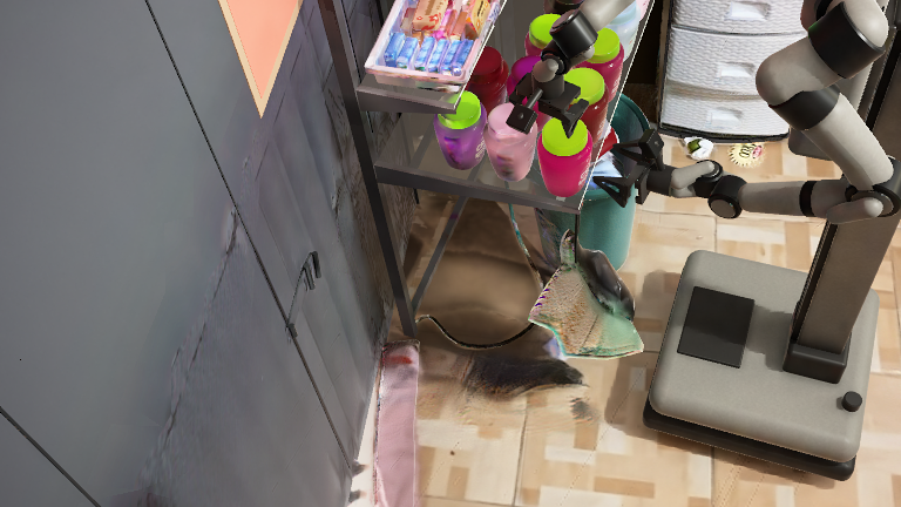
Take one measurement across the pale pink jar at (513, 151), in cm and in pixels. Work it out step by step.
Actual size ≈ 9.7 cm
Endpoints: (486, 152), (534, 151)
Size in the image = √((534 - 486)² + (152 - 151)²) = 48 px
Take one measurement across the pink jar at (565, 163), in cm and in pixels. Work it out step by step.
Actual size ≈ 9.9 cm
Endpoints: (539, 166), (589, 162)
Size in the image = √((589 - 539)² + (166 - 162)²) = 50 px
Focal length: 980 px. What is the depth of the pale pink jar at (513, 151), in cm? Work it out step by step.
Depth = focal length × actual size / size in the image = 980 × 9.7 / 48 = 198.0 cm
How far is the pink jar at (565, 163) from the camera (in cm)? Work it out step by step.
Depth = focal length × actual size / size in the image = 980 × 9.9 / 50 = 194.0 cm
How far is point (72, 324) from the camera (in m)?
1.11
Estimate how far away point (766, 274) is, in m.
2.46
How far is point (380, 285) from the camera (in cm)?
256.6
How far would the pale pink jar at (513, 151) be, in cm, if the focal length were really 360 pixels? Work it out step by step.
Depth = focal length × actual size / size in the image = 360 × 9.7 / 48 = 72.7 cm
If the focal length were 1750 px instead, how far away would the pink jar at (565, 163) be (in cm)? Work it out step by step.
Depth = focal length × actual size / size in the image = 1750 × 9.9 / 50 = 346.5 cm
